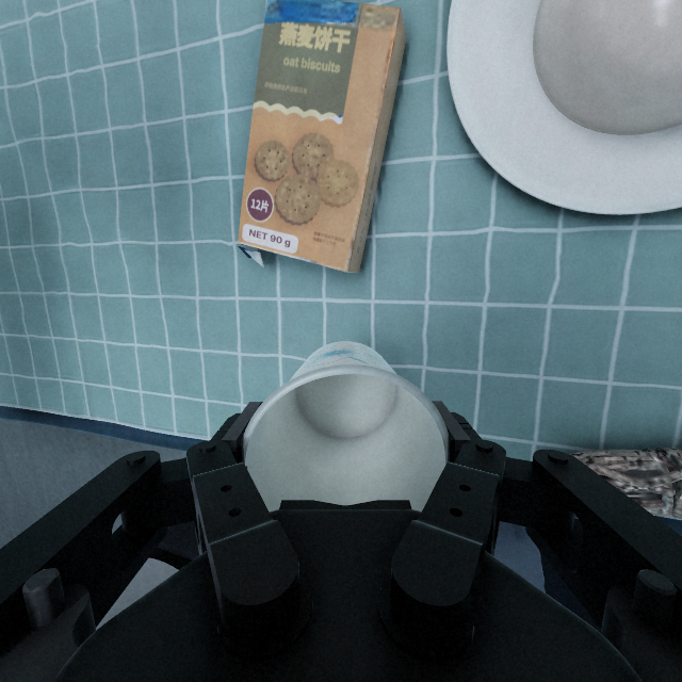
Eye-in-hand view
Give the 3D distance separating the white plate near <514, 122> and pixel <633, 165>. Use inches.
2.7 inches

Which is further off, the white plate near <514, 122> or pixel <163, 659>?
The white plate near <514, 122>

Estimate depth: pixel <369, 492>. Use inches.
6.0 inches

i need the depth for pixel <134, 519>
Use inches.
3.8 inches

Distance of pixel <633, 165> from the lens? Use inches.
7.5 inches

